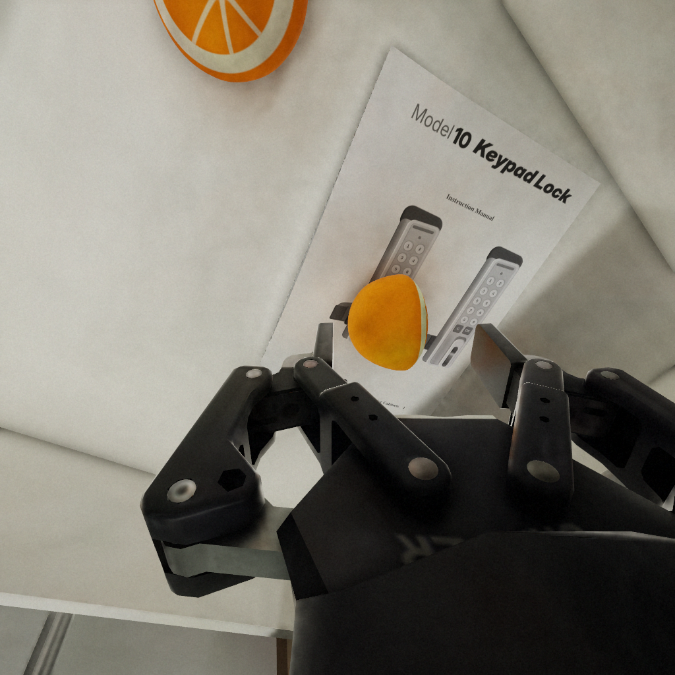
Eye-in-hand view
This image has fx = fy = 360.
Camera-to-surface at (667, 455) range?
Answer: roughly 4.0 in
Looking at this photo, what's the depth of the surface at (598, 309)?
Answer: roughly 10.6 in
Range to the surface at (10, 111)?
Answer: roughly 6.2 in
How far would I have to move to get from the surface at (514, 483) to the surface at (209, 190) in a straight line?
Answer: roughly 7.3 in
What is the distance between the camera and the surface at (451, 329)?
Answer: roughly 10.0 in
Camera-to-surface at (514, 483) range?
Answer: roughly 2.9 in
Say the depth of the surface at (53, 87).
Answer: roughly 6.1 in
